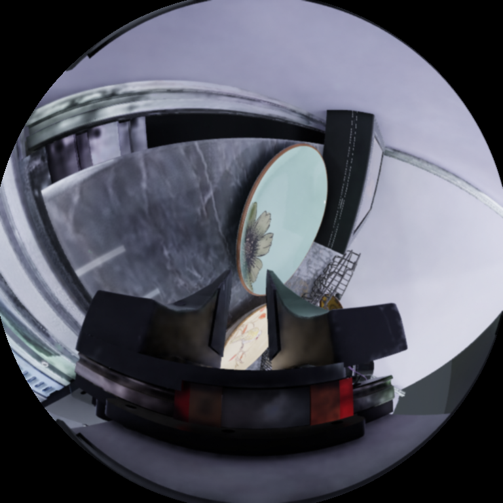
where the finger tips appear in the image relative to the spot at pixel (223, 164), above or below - Below
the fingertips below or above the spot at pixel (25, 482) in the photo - Above
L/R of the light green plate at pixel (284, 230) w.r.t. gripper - Right
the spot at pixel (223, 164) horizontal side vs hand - Left
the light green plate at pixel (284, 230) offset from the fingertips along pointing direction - 0.093 m
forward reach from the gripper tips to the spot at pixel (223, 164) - 0.057 m
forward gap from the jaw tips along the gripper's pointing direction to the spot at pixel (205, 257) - 0.018 m
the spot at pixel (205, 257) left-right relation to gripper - Left
